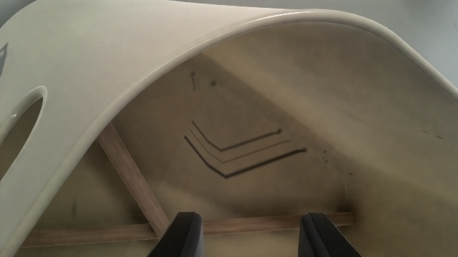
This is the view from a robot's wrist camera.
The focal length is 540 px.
Could you work out how far sideways the hand must move to line up with the brown wooden chopstick seen at (84, 234)? Measure in inches. Just the number. Use signs: + is left. -> 2.7
how much left or right till im lined up with pixel (363, 10)
Measure in inches. Just the number. Use signs: + is left. -> -2.7
distance from fingertips to pixel (429, 34)? Measure in inches. Just the number. -> 9.7
How much lateral travel brings the tool tip in line with pixel (402, 140)? Measure in inches. Just the number. Positive means left. -> -2.3
i need the depth for the brown wooden chopstick seen at (84, 234)
Measure in inches. Just the number. -> 9.2
